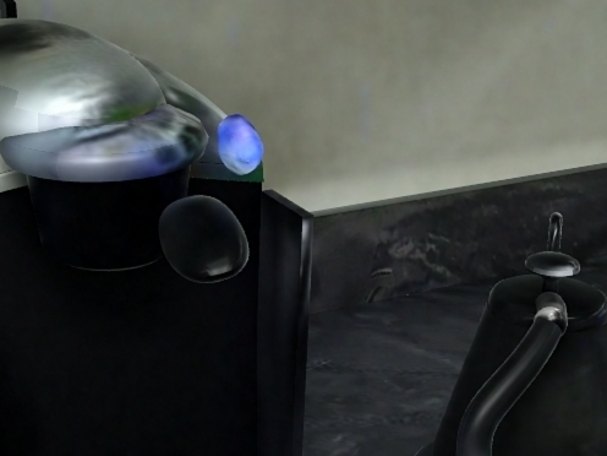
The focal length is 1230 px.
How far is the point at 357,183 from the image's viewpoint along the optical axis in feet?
3.882

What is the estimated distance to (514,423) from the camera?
2.549 ft

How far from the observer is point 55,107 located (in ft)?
2.326

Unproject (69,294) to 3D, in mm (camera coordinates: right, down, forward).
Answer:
(-151, 43, 781)

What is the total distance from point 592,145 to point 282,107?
0.383 metres

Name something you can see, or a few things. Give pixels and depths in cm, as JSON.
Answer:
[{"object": "black kettle", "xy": [536, 440], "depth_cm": 77.3}]

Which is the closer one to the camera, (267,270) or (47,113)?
(47,113)

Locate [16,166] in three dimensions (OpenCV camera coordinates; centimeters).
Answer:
(-16.7, -3.6, 70.6)

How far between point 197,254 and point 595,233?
2.636 feet

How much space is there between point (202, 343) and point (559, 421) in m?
0.239

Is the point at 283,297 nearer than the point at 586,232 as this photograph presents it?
Yes

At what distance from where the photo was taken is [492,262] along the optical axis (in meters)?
1.279

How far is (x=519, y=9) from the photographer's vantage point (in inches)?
47.86

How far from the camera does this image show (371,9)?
3.710 ft

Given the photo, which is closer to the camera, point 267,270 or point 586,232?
point 267,270

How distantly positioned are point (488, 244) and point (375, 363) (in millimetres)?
243

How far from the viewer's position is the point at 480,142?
4.078 feet

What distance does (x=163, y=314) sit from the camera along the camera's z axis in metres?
0.815
